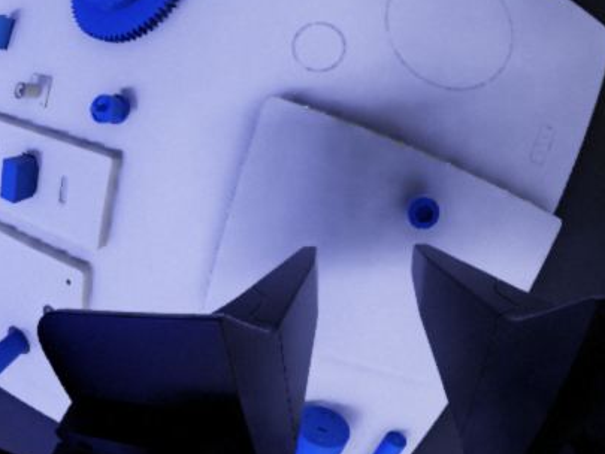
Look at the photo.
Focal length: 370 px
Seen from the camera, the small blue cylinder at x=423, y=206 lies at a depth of 6 inches.
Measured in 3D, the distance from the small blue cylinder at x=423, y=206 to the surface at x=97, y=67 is 7 inches.
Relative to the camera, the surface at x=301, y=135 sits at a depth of 6 inches.
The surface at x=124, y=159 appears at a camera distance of 7 inches.
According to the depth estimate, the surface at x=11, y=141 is 6 inches from the camera.
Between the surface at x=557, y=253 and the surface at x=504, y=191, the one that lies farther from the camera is the surface at x=557, y=253.
